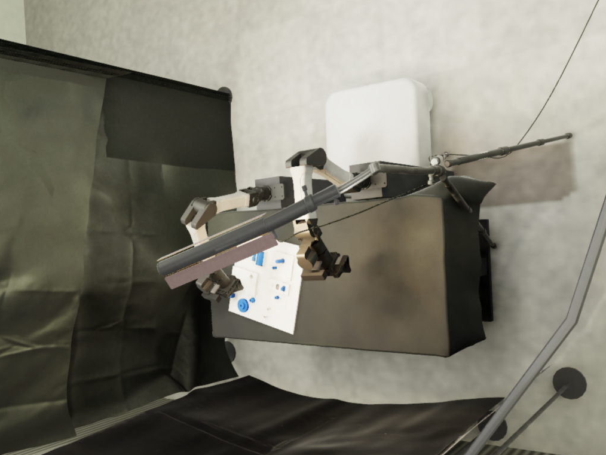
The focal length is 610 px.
<question>Next: the light stand near (206,268) or the spot at (275,85), which is closer to the camera?</question>
<answer>The light stand near (206,268)</answer>
<question>dist the light stand near (206,268) to the spot at (227,271)?</question>
<answer>0.99 m</answer>
<question>From the camera's point of view, how much farther is the spot at (297,30) than the spot at (585,396)?</question>
<answer>0.87 m</answer>
<question>i need the depth for the spot at (274,366)</question>
<answer>3.65 m</answer>
<question>What distance separates the spot at (297,30) from the spot at (568,5)?</question>
<answer>1.47 m</answer>
<question>What's the range from the camera to the spot at (227,271)?</question>
<answer>2.84 m</answer>
